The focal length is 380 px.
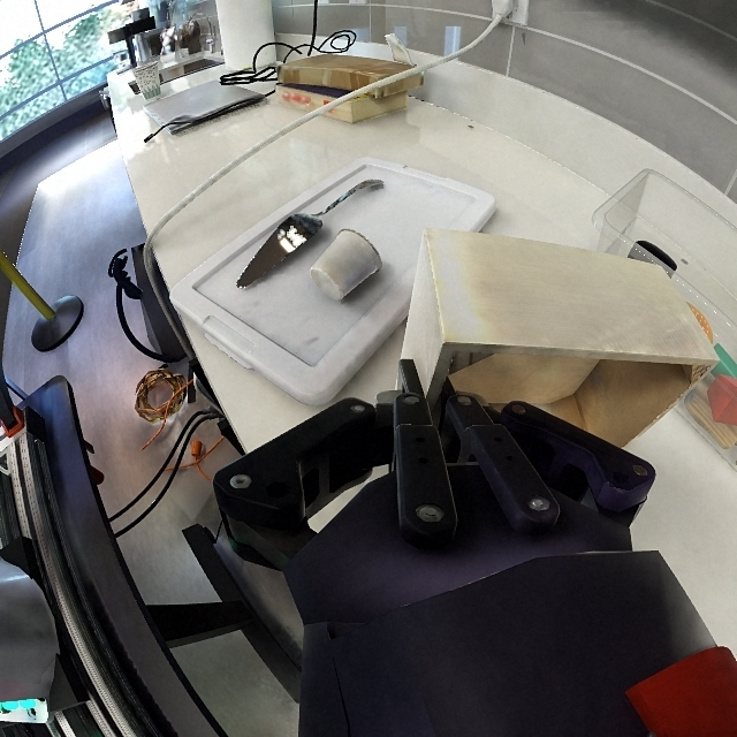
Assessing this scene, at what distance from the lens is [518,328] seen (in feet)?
0.38

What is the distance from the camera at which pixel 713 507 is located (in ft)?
0.70

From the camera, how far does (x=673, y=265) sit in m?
0.28

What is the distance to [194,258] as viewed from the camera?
1.238 feet

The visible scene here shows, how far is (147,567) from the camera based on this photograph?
3.056ft

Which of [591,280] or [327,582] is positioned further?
[591,280]

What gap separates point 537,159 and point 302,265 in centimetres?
44.5

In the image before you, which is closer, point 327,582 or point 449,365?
point 327,582

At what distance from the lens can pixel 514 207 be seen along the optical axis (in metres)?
0.42

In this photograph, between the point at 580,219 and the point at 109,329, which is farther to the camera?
the point at 109,329

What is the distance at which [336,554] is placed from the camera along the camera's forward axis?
0.07 meters

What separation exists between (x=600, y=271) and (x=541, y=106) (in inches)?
20.74

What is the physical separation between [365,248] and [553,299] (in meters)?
0.20

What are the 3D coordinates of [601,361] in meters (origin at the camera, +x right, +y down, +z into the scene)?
(0.146, -0.005, 0.208)

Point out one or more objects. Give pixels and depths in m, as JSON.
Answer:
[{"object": "spatula", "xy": [286, 244], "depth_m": 0.348}, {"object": "small white container", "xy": [344, 272], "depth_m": 0.293}, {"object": "stanchion", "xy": [58, 332], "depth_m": 1.417}, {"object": "white power cable", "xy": [150, 241], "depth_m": 0.387}]

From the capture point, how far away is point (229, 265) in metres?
0.35

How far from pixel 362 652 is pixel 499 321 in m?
0.10

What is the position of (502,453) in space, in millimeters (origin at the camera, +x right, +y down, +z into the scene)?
(35, 22, 94)
